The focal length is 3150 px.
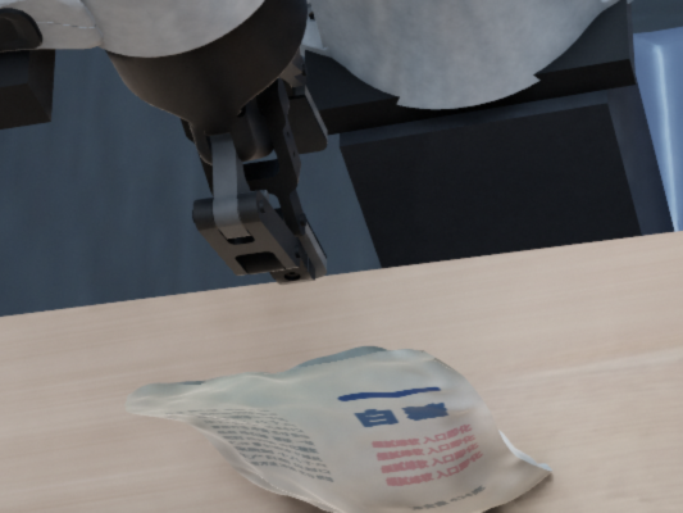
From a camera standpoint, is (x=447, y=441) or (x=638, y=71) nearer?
(x=447, y=441)

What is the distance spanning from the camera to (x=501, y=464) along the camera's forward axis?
4.591 ft

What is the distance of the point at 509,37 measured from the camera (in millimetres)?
1580

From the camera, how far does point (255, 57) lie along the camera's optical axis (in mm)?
1121

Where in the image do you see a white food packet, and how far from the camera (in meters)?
(318, 418), 1.360 meters

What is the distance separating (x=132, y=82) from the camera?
3.731 feet

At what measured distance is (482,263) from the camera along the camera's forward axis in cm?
153.7

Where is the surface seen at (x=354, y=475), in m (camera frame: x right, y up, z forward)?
(0.006, -0.097, 1.390)

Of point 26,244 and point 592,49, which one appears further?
point 26,244

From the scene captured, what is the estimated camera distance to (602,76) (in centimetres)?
159.4

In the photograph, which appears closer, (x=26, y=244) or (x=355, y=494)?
(x=355, y=494)

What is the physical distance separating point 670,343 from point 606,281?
0.175 ft

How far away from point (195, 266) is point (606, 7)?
1.04 meters

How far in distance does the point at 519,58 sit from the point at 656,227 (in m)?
0.20

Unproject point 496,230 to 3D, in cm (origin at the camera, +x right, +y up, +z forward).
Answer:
(8.2, 1.4, 166.3)

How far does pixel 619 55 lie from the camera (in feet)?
5.21

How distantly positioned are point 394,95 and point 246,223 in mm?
474

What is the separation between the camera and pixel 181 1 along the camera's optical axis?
1.07m
